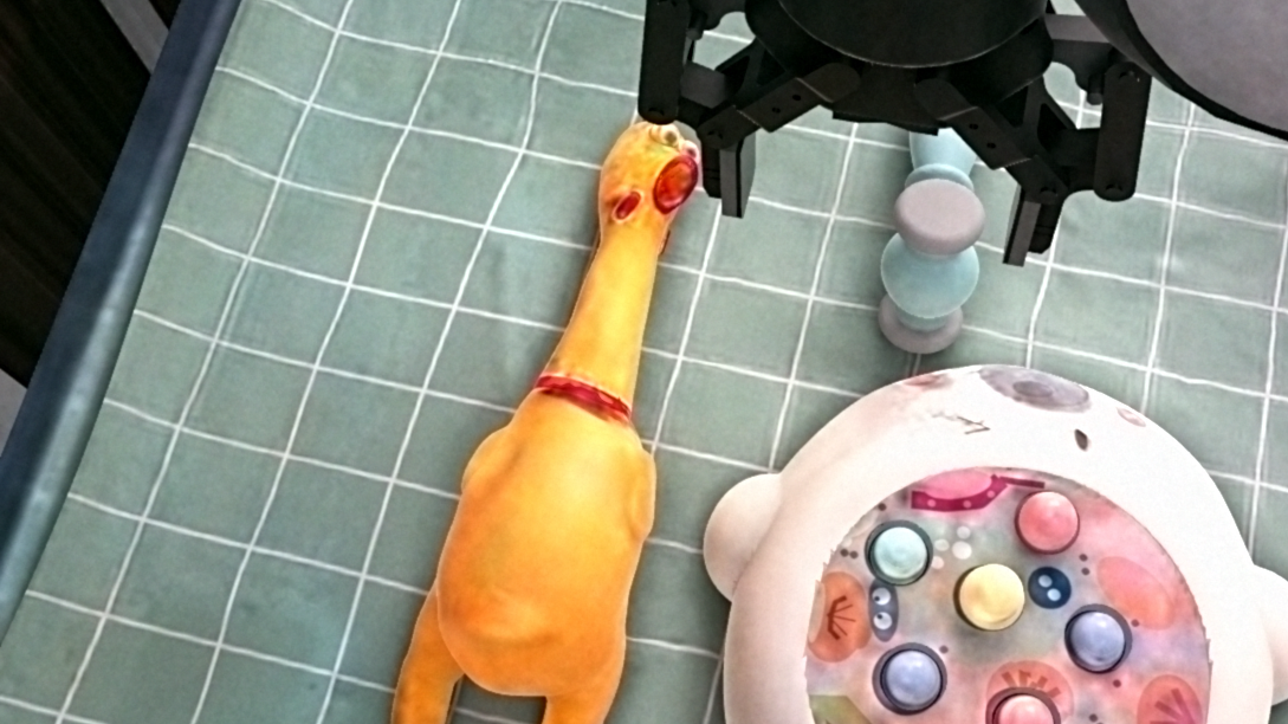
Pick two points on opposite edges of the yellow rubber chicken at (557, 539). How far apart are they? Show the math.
Physical size ~ 6.8 cm
Endpoints: (457, 508), (636, 565)
Size in the image = sqrt((636 - 457)**2 + (565 - 508)**2) = 188 px
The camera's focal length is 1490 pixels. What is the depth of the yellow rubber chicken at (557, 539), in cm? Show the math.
Depth = focal length * physical size / size in the image = 1490 * 6.8 / 188 = 53.9 cm
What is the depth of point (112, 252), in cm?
63.7
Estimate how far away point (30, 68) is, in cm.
108.9
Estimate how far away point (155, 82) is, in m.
0.669
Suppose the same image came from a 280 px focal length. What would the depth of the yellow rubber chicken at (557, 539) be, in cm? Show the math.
Depth = focal length * physical size / size in the image = 280 * 6.8 / 188 = 10.1 cm
